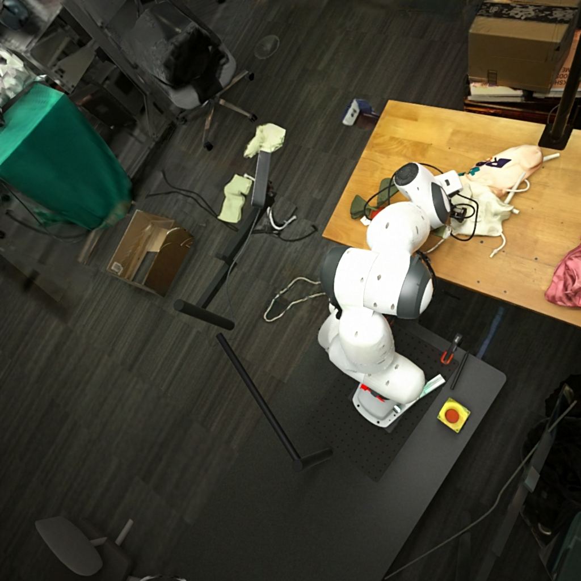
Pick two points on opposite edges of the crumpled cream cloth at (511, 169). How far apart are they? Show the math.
True span ≈ 23.4 cm
Endpoints: (471, 188), (542, 156)
Span in the image = √((542 − 471)² + (188 − 156)²) = 78 px
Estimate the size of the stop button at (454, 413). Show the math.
True span ≈ 7.2 cm
Endpoints: (447, 424), (460, 404)
Span in the image = √((460 − 447)² + (424 − 404)²) = 24 px
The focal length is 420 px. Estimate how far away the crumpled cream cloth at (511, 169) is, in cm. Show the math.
Depth = focal length × true span ÷ span in the image = 420 × 23.4 ÷ 78 = 126.0 cm
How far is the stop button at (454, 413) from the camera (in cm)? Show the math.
Depth = focal length × true span ÷ span in the image = 420 × 7.2 ÷ 24 = 126.0 cm
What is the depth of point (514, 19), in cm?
159.8
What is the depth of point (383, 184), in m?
1.397
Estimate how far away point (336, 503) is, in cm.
137.9
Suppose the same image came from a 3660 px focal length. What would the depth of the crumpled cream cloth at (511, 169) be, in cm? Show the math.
Depth = focal length × true span ÷ span in the image = 3660 × 23.4 ÷ 78 = 1098.0 cm
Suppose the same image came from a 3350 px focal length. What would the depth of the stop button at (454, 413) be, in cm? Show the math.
Depth = focal length × true span ÷ span in the image = 3350 × 7.2 ÷ 24 = 1005.0 cm
